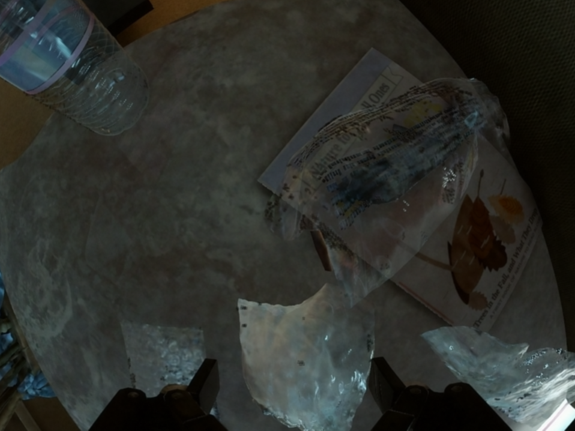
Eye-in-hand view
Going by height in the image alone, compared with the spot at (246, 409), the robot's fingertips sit higher.
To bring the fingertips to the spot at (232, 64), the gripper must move 0.048 m left, 0.216 m up and 0.040 m forward.
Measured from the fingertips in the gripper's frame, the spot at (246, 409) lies 0.036 m left, 0.065 m down and 0.037 m forward.
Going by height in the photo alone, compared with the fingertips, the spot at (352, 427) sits lower.
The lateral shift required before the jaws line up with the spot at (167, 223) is 0.092 m left.
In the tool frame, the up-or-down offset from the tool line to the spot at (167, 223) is 0.087 m up.
